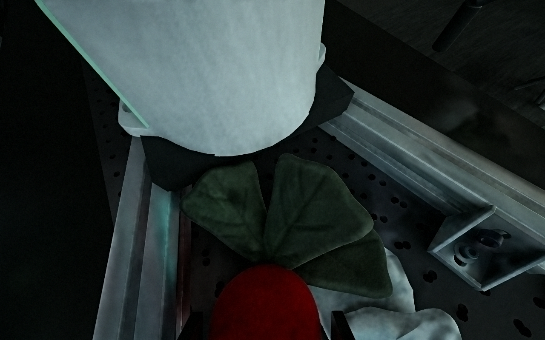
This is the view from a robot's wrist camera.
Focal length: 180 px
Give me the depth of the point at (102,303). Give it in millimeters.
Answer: 109 mm.
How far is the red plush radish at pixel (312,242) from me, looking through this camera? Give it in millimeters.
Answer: 107 mm.
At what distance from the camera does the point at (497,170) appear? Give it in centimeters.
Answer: 14.0 cm.
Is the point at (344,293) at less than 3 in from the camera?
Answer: No.
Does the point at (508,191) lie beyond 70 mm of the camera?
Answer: Yes.
